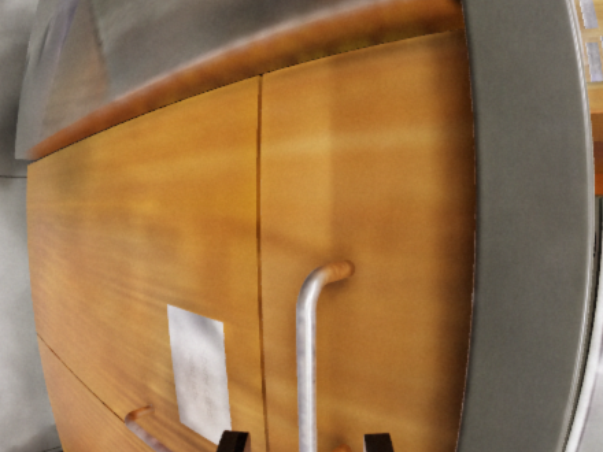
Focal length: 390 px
A string stretched from the surface at x=4, y=432 to the surface at x=546, y=425 would measure 939 millimetres.
In the real scene, the surface at x=214, y=233 and the surface at x=292, y=395 are separated by 104 millimetres, point to point.
From where the picture was taken, the surface at x=476, y=382 is about 114 millimetres away.
Of the surface at x=214, y=233 and the surface at x=4, y=432, the one nearer the lens is the surface at x=214, y=233.
Looking through the camera, the surface at x=36, y=229 is about 522 millimetres away.
In the real scene, the surface at x=74, y=219 and the surface at x=36, y=229 are separated by 210 millimetres, point to point.
